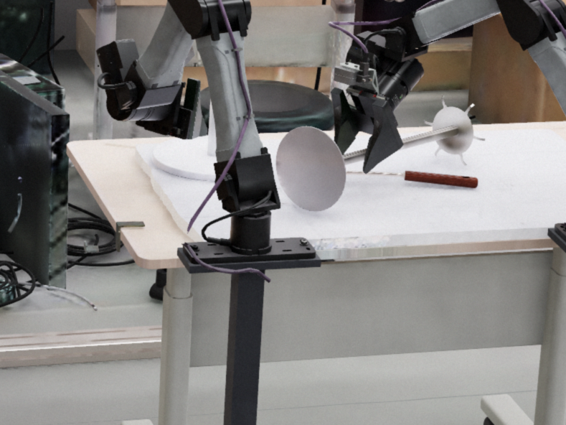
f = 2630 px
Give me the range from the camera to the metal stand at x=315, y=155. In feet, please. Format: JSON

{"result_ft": 14.1}

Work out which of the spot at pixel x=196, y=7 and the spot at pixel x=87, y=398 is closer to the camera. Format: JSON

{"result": "spot at pixel x=196, y=7"}

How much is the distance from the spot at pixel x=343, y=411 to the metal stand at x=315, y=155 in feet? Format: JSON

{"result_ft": 3.3}

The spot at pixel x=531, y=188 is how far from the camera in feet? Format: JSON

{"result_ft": 14.8}

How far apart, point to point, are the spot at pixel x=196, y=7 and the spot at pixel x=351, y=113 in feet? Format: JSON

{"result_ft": 1.6}

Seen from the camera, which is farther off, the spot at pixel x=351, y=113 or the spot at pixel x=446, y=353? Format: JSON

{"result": "spot at pixel x=446, y=353"}

